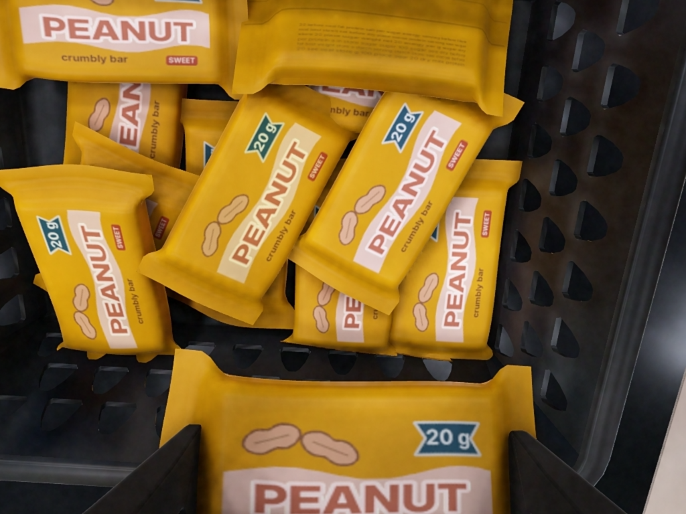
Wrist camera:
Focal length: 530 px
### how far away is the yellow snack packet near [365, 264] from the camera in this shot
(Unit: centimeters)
Approximately 16.0 centimeters.

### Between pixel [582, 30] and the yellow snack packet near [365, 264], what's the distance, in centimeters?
About 8.5 centimeters.

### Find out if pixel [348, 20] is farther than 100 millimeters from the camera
yes

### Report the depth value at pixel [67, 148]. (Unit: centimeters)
16.3 centimeters or so.

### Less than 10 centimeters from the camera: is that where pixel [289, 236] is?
no

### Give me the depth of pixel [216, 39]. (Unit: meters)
The camera is 0.143 meters from pixel [216, 39].

